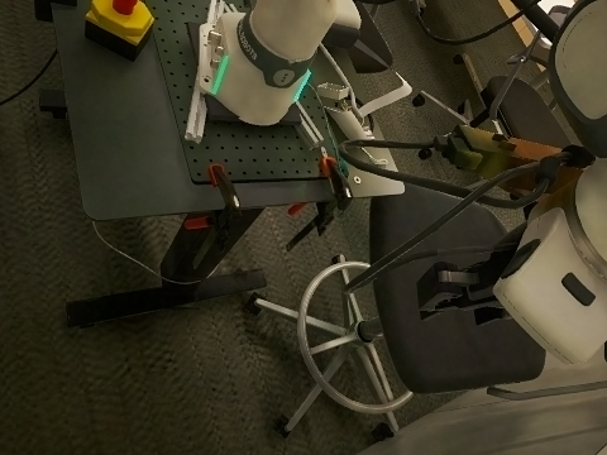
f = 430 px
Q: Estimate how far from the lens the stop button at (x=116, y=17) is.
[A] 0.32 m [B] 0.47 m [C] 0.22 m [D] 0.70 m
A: D
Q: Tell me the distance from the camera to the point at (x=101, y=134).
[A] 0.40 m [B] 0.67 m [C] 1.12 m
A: B
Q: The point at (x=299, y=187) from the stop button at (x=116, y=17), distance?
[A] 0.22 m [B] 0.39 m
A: B
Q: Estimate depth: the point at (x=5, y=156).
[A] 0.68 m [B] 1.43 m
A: B
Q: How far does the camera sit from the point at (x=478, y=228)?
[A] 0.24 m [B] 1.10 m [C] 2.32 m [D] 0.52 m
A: B
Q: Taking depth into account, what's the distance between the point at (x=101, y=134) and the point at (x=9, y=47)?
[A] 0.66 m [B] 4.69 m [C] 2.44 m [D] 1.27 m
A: D
